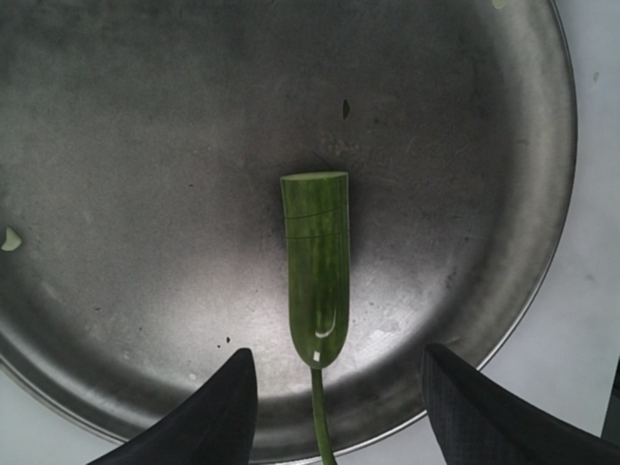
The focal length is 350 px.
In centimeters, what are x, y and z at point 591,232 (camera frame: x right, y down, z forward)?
(12.7, 0.0, 16.0)

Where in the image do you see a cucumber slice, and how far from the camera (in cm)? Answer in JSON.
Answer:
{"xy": [328, 186], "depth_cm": 12.9}

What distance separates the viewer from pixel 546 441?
6.4 centimetres

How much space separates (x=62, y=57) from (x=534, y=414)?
196mm

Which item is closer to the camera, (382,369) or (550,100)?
(550,100)

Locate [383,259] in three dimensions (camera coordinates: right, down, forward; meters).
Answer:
(0.033, 0.012, 0.159)

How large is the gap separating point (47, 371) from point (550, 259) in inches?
8.58

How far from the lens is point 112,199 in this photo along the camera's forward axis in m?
0.153

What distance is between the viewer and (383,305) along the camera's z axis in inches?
6.39

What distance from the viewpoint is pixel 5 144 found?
5.86 inches

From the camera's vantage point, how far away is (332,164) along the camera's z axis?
152 millimetres

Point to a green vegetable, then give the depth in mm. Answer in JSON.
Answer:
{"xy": [321, 347], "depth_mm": 138}

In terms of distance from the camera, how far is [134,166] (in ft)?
0.496

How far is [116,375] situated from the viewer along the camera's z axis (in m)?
0.164

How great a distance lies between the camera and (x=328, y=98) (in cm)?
14.7

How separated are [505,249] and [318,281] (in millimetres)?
85

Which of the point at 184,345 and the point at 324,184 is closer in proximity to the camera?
the point at 324,184

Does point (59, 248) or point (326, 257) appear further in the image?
point (59, 248)

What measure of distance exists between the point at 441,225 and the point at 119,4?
0.160 metres
